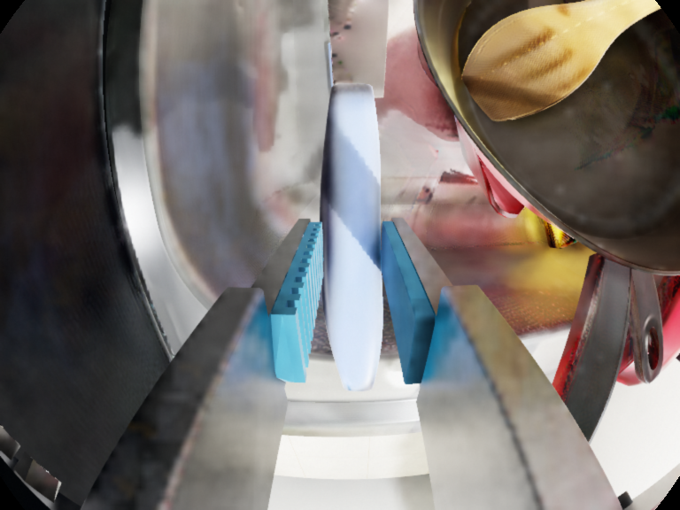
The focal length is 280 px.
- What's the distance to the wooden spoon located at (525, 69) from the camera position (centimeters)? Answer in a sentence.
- The distance between the lens and the wooden spoon located at (525, 69) is 10.2 centimeters.
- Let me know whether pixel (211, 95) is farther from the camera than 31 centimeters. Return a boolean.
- False
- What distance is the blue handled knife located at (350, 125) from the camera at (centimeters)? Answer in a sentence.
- From the lens, the blue handled knife located at (350, 125) is about 7.7 centimeters away.
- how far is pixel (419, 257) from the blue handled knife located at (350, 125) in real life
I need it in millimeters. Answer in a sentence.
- The distance of the blue handled knife located at (350, 125) from pixel (419, 257) is about 45 millimeters.
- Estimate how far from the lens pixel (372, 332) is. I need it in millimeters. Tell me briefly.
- The depth of pixel (372, 332) is 88 millimeters.
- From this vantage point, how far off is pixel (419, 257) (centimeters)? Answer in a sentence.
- From where the picture was taken, pixel (419, 257) is about 5.8 centimeters away.
